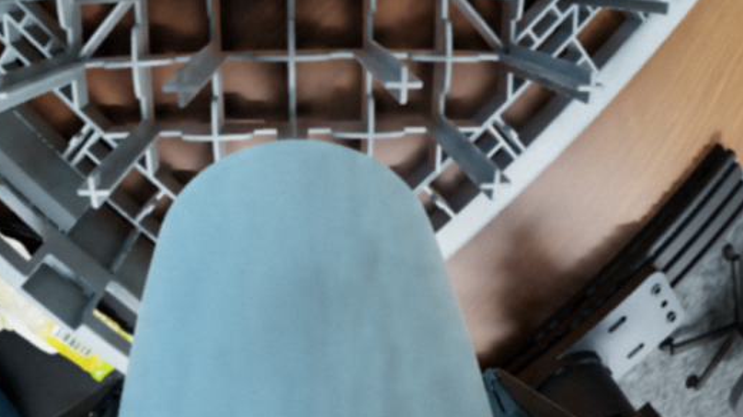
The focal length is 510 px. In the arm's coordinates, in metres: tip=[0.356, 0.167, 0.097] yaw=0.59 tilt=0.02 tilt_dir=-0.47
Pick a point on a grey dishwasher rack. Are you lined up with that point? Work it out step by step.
Grey dishwasher rack: pixel (89, 264)
Going straight down, the gripper lands at: (296, 206)
Gap right in the picture ≈ -0.097 m
Gap up in the picture ≈ -0.044 m
Picture right, in the arm's axes = (cos(yaw), sin(yaw)) = (cos(0.59), sin(0.59)) = (0.831, 0.556)
Picture up, in the arm's axes = (-sin(yaw), cos(yaw)) = (-0.556, 0.831)
Move = gap right * picture right + gap up * picture up = -0.097 * (0.831, 0.556) + (-0.044) * (-0.556, 0.831) = (-0.056, -0.090) m
New position = tip + move = (0.356, 0.167) + (-0.056, -0.090) = (0.300, 0.077) m
Length of the move = sqrt((-0.056)^2 + (-0.090)^2) = 0.106 m
Lined up (within 0.02 m)? 0.106 >= 0.02, so no
